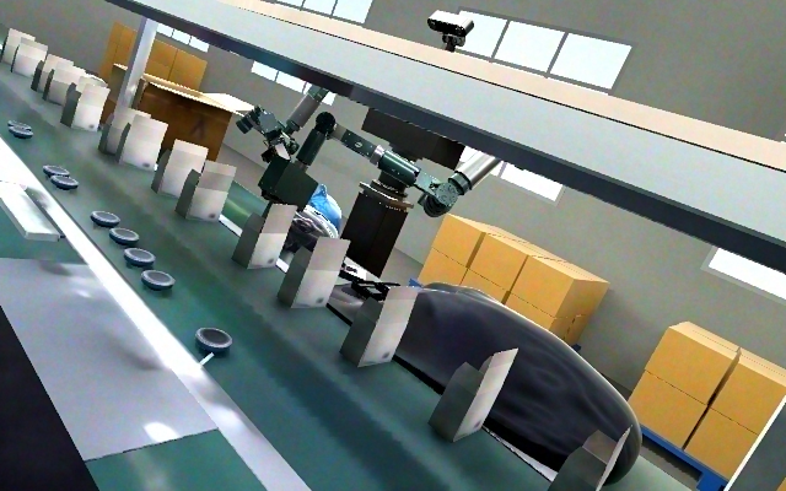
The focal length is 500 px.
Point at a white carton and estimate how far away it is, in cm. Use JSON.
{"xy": [79, 119], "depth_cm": 168.7}
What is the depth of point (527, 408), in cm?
87.9
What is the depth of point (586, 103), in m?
0.411
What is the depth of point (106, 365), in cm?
61.4
